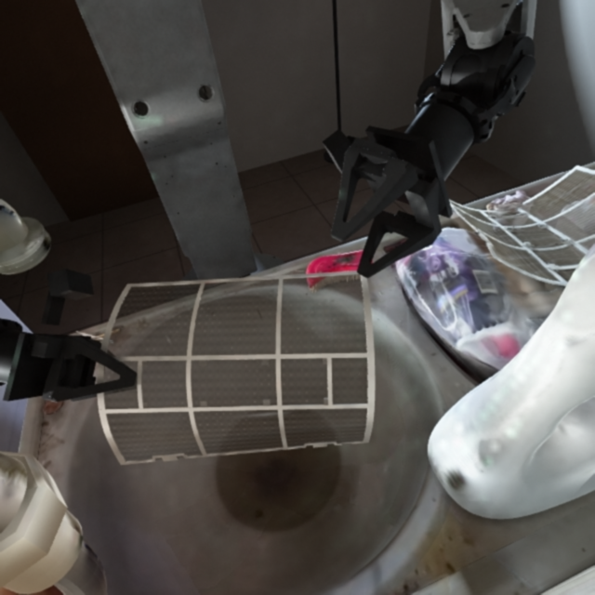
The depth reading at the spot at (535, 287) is 47 centimeters.
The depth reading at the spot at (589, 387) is 23 centimeters.
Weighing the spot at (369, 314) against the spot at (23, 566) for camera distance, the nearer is the spot at (23, 566).
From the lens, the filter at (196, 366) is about 41 centimeters away.
